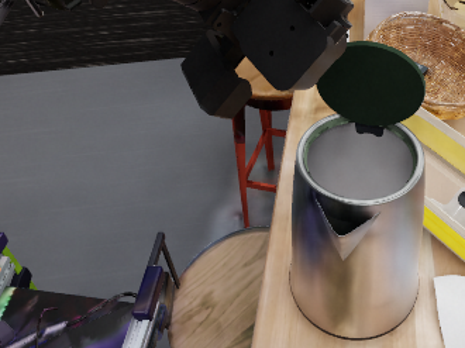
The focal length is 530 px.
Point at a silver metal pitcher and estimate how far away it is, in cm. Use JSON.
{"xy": [357, 255], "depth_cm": 48.2}
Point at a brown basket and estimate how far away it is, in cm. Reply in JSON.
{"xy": [453, 51], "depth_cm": 87.0}
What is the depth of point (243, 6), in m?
0.32
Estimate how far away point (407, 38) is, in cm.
90.0
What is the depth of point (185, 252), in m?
1.77
